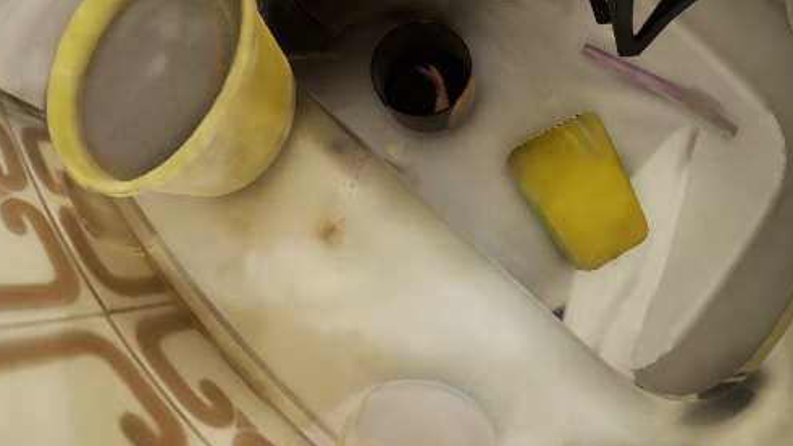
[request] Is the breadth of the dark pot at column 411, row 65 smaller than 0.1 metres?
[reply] yep
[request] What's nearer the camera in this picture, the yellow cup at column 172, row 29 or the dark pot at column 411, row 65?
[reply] yellow cup
